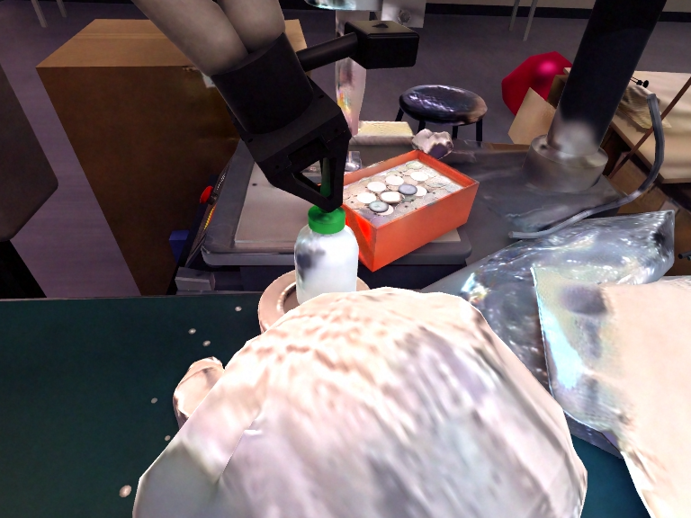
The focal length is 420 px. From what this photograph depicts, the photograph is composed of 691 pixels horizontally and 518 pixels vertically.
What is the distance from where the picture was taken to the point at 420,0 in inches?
18.72

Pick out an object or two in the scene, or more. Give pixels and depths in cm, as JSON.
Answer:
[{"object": "round stool", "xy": [428, 110], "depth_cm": 131.8}, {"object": "dark cable", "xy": [685, 255], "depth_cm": 58.4}, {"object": "orange box", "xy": [432, 220], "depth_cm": 55.2}]

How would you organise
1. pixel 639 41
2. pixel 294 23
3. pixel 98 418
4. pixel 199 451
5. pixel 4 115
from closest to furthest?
pixel 199 451
pixel 98 418
pixel 639 41
pixel 4 115
pixel 294 23

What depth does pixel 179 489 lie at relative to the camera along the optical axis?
237 mm

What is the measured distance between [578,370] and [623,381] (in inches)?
1.60

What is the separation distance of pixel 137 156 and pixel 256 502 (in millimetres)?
1078

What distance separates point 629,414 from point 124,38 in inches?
52.61

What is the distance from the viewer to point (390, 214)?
1.736 feet

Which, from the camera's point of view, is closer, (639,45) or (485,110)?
(639,45)

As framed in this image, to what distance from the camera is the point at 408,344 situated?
0.878 ft

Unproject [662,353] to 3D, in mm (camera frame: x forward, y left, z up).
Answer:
(427, -333, -100)

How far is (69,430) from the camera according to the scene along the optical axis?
406mm

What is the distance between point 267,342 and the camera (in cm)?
28.0

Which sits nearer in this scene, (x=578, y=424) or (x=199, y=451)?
(x=199, y=451)

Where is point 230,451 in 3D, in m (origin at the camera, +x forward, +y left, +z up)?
(0.240, 0.066, -0.110)

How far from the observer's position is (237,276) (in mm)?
636

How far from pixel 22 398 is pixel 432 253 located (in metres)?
0.493

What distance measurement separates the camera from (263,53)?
0.248 m
